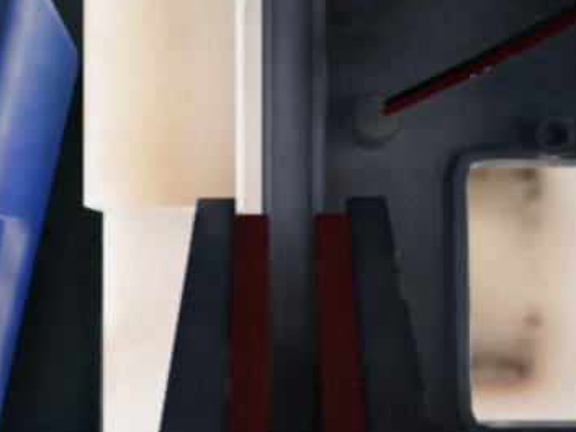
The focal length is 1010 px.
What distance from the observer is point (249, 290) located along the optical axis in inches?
3.26

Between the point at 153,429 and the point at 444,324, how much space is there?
0.132 ft

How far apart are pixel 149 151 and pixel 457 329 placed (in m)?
0.042

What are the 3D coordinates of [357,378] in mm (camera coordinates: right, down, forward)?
(5, 12, 76)

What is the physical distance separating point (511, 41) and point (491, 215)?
0.043 m

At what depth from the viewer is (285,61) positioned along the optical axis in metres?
0.094

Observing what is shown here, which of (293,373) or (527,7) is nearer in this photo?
(293,373)

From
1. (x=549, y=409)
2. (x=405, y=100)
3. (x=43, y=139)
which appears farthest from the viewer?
(x=43, y=139)

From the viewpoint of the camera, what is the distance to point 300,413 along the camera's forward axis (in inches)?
3.60

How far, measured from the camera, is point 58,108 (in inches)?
6.60

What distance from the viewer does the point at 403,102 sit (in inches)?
4.47

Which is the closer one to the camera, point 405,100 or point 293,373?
point 293,373

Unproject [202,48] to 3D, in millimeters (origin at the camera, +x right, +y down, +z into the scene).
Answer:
(-10, -20, 120)

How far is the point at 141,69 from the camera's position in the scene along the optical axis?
0.120 meters

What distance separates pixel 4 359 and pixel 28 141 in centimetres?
4.0

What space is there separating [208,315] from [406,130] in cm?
5.2

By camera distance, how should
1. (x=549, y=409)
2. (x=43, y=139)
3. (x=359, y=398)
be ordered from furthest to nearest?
(x=43, y=139)
(x=549, y=409)
(x=359, y=398)

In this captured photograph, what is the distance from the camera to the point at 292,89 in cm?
9.4

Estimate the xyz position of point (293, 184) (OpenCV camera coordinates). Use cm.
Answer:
(0.1, -0.3, 9.3)

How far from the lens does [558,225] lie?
0.466ft

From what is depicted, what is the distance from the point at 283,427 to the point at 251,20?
2.76 inches

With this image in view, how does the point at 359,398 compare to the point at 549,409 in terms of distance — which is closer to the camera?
the point at 359,398

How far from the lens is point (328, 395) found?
75mm
